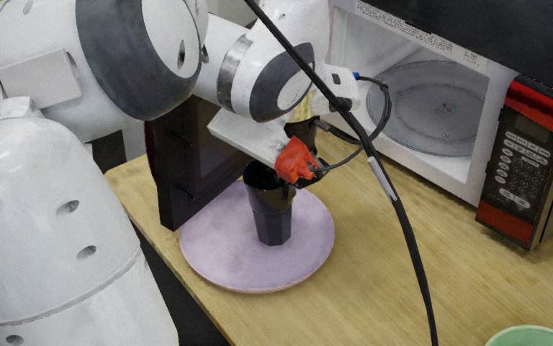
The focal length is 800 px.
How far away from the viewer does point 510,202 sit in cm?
120.8

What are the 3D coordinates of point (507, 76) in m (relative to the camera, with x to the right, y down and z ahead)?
(0.327, -0.137, 1.141)

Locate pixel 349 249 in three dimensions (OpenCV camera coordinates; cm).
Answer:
(11.6, 12.1, 127.4)

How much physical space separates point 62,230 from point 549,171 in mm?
833

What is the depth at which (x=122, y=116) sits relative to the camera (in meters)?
0.53

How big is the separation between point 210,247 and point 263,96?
450mm

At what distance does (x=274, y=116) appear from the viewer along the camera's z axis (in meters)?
0.92

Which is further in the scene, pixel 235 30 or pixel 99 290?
pixel 235 30

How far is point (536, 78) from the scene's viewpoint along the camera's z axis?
1.11 metres

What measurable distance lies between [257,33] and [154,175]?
40.4 cm

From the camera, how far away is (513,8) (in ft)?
4.13

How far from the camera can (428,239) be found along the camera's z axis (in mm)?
1287

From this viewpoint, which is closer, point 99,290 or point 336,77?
point 99,290

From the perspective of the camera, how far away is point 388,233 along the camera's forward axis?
1298 mm

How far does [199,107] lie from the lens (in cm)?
115.9

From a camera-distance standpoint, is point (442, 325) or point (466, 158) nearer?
point (442, 325)

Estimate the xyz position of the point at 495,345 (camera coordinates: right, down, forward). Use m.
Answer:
(0.297, 0.234, 1.092)

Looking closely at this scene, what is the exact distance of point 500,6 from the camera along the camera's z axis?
1.26 metres

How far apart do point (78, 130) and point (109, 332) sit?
0.14 m

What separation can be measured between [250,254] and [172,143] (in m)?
0.24

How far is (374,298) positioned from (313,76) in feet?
2.16

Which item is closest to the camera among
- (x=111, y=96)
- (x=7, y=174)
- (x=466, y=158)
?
(x=7, y=174)

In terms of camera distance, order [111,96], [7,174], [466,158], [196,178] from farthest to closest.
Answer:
[466,158], [196,178], [111,96], [7,174]
